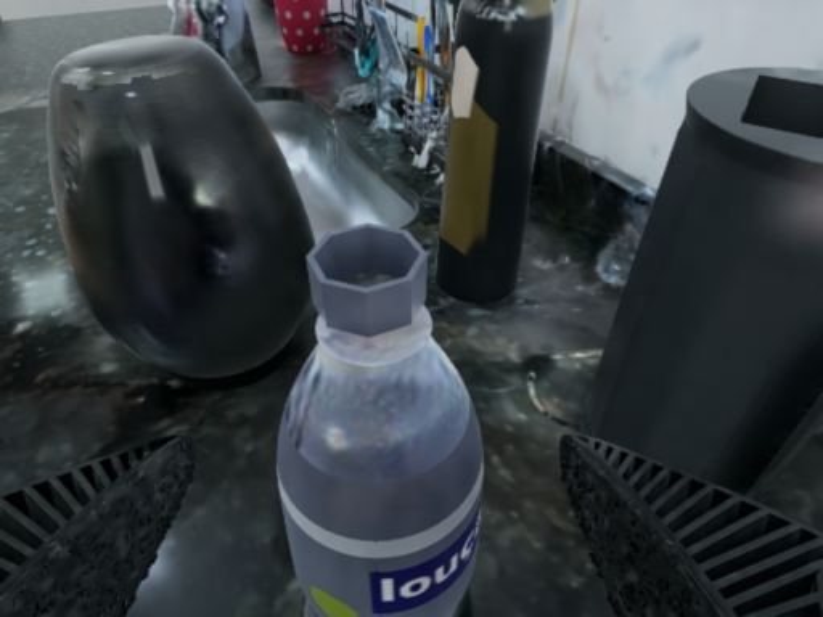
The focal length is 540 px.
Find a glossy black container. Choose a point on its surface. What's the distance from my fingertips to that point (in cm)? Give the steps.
Where the fingertips would meet: pixel (382, 414), depth ≈ 13.9 cm
Glossy black container: pixel (142, 187), depth ≈ 24.9 cm
Ahead = object depth - fingertip depth = 24.9 - 13.9 = 11.0 cm
Right of the fingertips ≈ -11.7 cm
Down from the fingertips ≈ -8.3 cm
Total distance = sqrt(ahead^2 + right^2 + down^2) = sqrt(11.0^2 + (-11.7)^2 + (-8.3)^2) = 18.1 cm
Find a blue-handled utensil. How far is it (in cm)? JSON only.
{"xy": [429, 49], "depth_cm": 52.3}
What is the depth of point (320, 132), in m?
0.772
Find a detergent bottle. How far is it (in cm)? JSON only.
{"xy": [391, 476], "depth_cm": 11.2}
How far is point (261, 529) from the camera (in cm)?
28.4
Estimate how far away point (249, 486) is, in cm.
30.3
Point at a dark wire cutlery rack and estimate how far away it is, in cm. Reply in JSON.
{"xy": [405, 132], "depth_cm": 62.0}
